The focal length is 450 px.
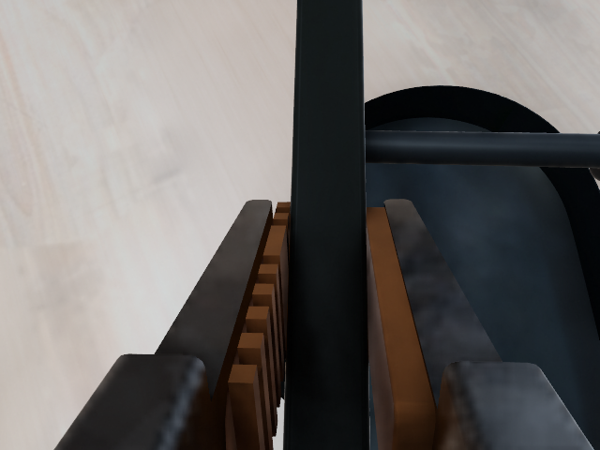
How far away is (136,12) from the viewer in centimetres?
34.4

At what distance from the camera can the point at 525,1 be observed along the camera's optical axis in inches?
12.72

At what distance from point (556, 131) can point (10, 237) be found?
33.1cm

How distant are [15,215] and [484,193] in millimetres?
295

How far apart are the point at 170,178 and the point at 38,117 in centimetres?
11.1

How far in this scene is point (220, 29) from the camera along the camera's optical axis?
1.093ft

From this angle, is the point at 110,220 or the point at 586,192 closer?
the point at 586,192

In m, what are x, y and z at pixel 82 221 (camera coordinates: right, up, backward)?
(-0.140, 0.002, -0.291)

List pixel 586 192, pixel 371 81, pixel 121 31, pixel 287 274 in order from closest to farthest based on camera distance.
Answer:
pixel 287 274 < pixel 586 192 < pixel 371 81 < pixel 121 31

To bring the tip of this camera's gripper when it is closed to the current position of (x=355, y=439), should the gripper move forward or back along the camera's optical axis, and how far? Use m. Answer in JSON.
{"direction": "back", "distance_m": 0.017}

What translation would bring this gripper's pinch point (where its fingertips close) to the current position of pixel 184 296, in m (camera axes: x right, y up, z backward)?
(-0.073, -0.039, -0.199)

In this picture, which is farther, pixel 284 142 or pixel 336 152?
pixel 284 142

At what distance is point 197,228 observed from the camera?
11.18 inches

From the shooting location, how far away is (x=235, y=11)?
0.338m

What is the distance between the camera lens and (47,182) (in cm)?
30.1

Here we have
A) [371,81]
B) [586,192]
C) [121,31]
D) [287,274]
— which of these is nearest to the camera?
[287,274]

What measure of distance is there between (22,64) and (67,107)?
0.187 ft

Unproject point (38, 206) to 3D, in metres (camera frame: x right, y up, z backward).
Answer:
(-0.171, 0.012, -0.296)

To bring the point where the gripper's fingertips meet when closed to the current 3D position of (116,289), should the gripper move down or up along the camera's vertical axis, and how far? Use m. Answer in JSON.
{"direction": "down", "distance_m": 0.036}

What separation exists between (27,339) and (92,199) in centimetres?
9.3

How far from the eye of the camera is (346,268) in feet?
0.200

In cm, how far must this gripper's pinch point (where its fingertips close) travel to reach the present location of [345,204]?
1.0

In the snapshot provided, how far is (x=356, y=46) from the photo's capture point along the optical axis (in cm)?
7.1

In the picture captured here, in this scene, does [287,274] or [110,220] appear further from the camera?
[110,220]

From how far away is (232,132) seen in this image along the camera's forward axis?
11.98 inches

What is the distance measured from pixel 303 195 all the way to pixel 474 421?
4.2cm

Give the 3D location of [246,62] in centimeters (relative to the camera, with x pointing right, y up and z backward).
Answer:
(-3.8, 11.6, -32.2)
